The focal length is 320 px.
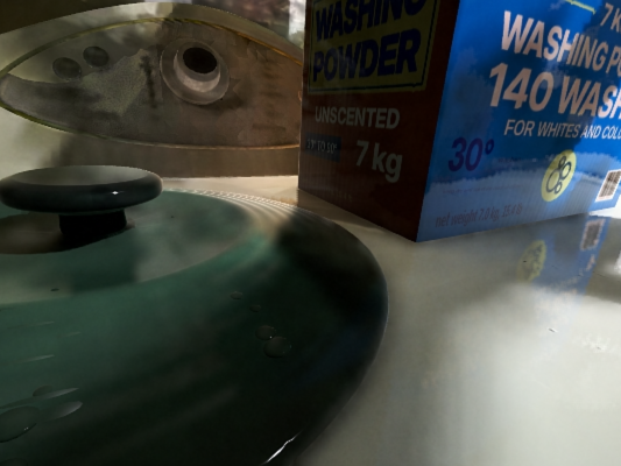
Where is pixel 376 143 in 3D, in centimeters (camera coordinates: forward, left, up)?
(20.5, -4.3, 5.7)

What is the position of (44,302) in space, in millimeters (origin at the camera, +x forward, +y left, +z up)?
(81, 66, -17)

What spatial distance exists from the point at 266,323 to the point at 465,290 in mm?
90

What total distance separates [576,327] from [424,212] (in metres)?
0.086

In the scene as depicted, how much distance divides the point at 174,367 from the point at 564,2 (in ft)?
0.828

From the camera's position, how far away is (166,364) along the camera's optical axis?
7.1cm

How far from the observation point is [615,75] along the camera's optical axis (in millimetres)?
226

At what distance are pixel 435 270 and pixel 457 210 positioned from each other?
6.0 centimetres

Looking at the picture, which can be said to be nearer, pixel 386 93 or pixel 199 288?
pixel 199 288

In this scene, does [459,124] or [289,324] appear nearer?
[289,324]

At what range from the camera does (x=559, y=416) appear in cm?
7.7

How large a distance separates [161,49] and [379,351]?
363 millimetres

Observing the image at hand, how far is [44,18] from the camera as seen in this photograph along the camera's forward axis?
1.603ft

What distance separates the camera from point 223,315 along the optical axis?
8.7 centimetres

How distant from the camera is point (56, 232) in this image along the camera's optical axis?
0.428ft

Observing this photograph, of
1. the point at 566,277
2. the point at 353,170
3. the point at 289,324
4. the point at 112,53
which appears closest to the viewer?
the point at 289,324

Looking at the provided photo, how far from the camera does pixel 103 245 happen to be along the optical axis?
0.126m

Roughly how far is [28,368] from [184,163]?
28.9 cm

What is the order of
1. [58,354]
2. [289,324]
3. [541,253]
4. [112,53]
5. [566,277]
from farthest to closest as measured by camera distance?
[112,53], [541,253], [566,277], [289,324], [58,354]

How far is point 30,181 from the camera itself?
0.113 metres

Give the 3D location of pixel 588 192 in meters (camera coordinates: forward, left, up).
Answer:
(0.276, -0.242, 0.035)

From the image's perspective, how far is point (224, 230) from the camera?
0.478 ft
